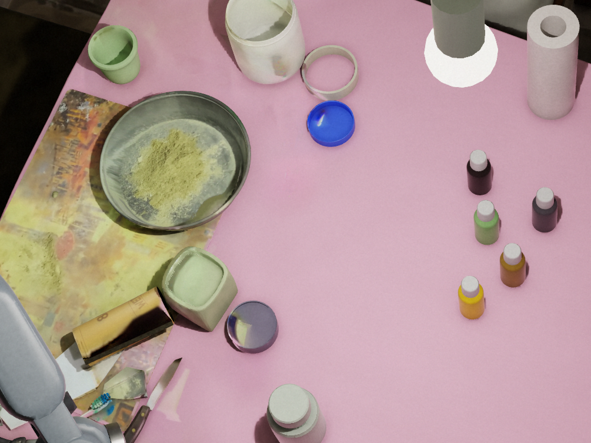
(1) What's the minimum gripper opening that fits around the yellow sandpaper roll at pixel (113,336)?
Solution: Roughly 0.06m
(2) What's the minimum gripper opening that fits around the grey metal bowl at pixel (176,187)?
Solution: Roughly 0.22m
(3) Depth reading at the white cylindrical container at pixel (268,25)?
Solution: Roughly 2.25m
